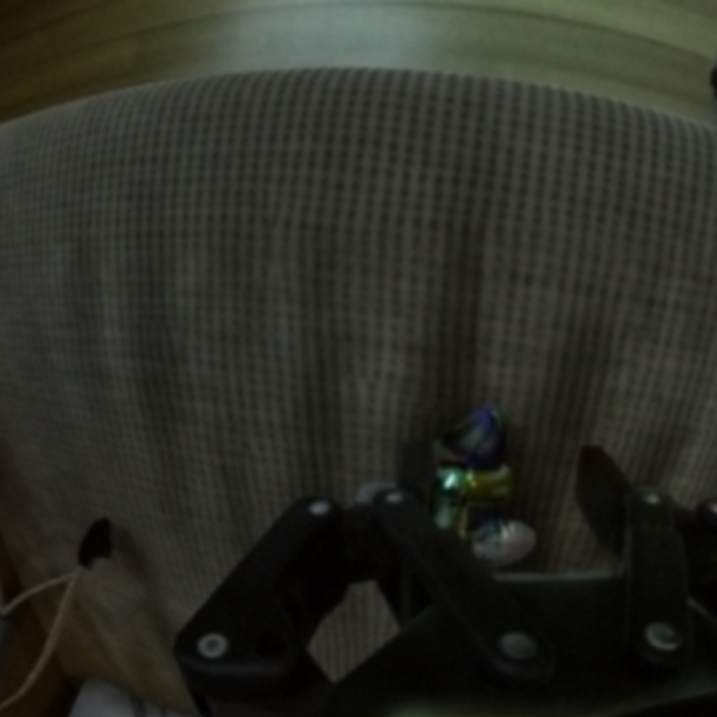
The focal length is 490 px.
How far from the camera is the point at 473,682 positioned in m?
0.061

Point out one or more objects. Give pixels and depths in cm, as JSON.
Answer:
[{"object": "small green toy", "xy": [473, 442], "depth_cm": 17.5}]

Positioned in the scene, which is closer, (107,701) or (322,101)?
(322,101)

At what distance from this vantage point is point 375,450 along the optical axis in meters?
0.206

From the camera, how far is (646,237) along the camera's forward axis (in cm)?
16.1

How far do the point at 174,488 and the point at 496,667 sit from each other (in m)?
0.216

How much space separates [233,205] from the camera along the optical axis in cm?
18.7

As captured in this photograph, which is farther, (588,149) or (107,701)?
(107,701)

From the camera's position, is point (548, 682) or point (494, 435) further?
point (494, 435)

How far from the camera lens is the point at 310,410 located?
0.675ft

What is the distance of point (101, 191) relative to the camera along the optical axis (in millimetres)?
197

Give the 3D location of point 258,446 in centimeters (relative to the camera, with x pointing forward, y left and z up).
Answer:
(21.7, 4.6, -3.9)

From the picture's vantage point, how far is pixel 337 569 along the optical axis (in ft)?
0.373

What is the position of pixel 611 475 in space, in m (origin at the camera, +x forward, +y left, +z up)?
(0.126, -0.074, -0.034)

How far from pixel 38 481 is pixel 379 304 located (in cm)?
25.2

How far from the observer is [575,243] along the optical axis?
0.168 meters

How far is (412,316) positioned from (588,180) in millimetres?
86

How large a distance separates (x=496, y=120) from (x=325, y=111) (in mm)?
65
